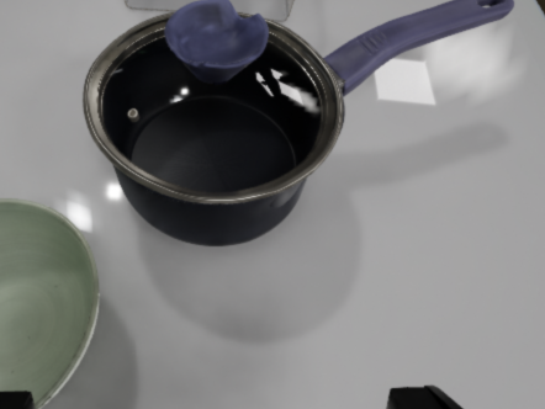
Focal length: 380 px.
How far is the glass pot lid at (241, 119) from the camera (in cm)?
25.1
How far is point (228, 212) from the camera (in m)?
0.23
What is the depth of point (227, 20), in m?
0.23
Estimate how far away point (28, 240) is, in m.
0.27
